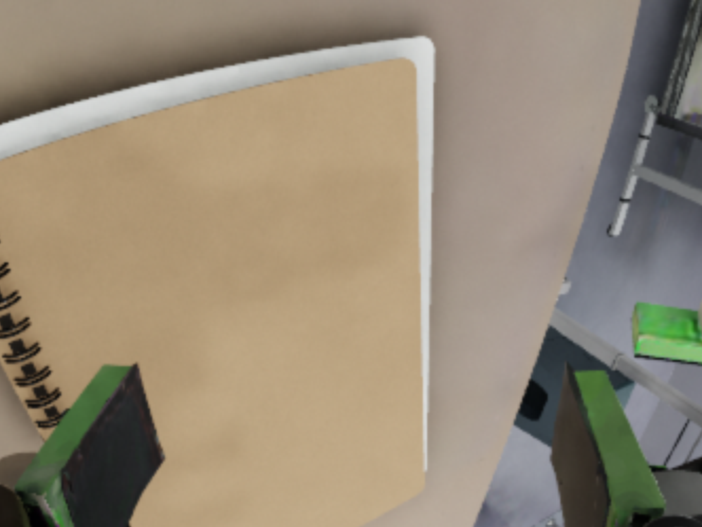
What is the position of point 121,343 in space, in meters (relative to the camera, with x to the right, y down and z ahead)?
(-0.067, 0.023, 0.162)

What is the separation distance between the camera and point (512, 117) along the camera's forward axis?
223 millimetres

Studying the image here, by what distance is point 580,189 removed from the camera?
26.8cm

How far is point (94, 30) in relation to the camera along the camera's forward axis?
0.13 meters

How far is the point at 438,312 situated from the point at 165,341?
0.12 metres

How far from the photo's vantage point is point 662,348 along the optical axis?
180 millimetres

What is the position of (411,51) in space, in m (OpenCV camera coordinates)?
(0.018, -0.066, 0.175)

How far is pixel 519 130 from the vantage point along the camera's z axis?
0.23m

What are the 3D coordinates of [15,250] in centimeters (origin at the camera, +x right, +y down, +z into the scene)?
(-8.6, -0.4, 13.5)

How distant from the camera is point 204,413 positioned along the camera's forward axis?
0.617 ft

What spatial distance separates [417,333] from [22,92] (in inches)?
6.33

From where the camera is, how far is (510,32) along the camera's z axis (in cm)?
20.3

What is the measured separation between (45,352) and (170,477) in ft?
0.23

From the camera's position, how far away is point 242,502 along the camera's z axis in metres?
0.22

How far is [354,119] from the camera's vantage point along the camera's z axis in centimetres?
17.0

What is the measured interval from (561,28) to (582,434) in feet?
0.61

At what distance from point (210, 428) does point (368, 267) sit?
7.7cm
